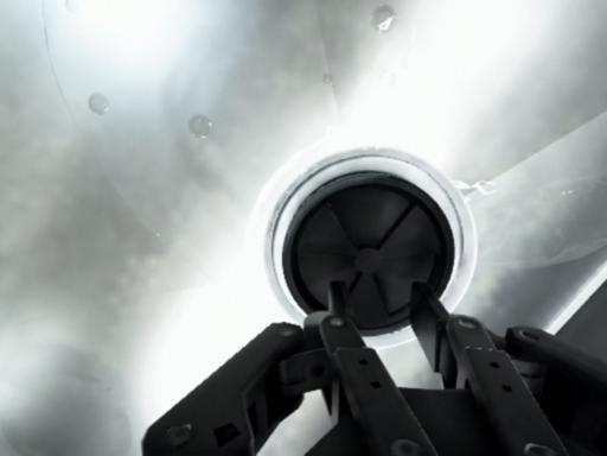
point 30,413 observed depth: 226 mm.
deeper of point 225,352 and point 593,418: Point 225,352.
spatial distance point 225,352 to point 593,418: 175 mm.
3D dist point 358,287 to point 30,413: 228 mm.
